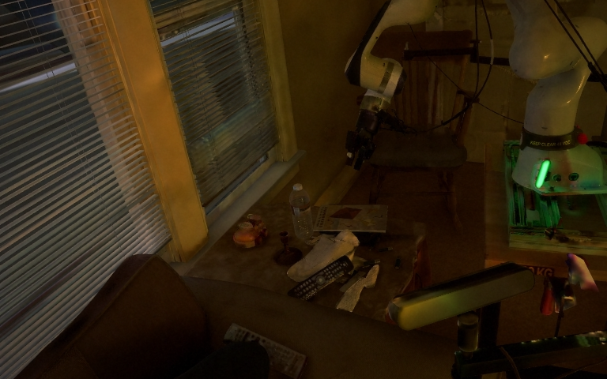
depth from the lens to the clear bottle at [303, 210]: 1.51 m
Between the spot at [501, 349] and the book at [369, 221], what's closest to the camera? the spot at [501, 349]
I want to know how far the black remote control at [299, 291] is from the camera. 1.31 m
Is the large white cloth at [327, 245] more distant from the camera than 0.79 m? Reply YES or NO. YES
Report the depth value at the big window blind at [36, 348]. 1.18 m
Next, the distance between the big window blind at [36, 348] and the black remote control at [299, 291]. 0.67 m
